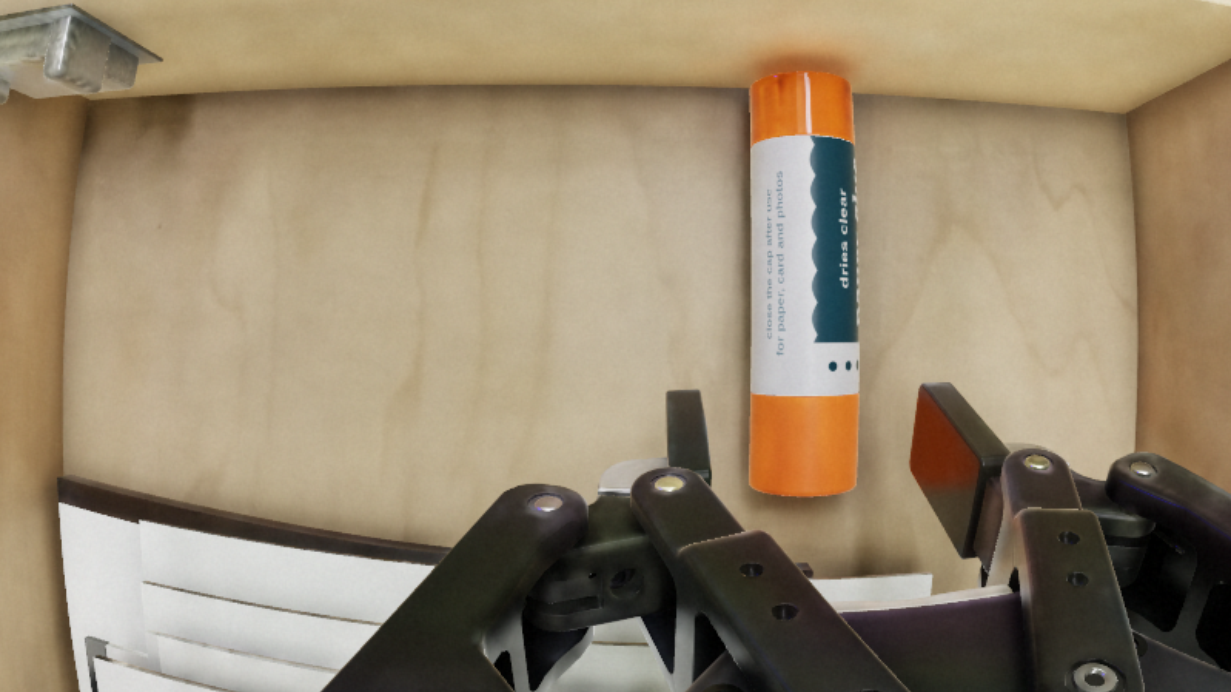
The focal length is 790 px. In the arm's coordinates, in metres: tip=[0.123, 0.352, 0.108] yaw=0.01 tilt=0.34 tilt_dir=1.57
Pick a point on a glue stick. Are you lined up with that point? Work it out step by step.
Glue stick: at (818, 282)
Where the gripper would land: (795, 418)
Error right in the image ≈ 0.005 m
Error up in the image ≈ 0.032 m
Image right, in the arm's axes = (cos(yaw), sin(yaw)) = (cos(0.01), sin(0.01)) = (1.000, 0.010)
Image up, in the arm's axes = (-sin(yaw), cos(yaw)) = (-0.010, 1.000)
Move = error right * image right + error up * image up = 0.005 * (1.000, 0.010) + 0.032 * (-0.010, 1.000) = (0.005, 0.032) m
Goal = tip + move = (0.123, 0.352) + (0.005, 0.032) = (0.128, 0.384) m
Distance to move = sqrt(0.005^2 + 0.032^2) = 0.032 m
Lined up (within 0.02 m)? 0.032 >= 0.02, so no
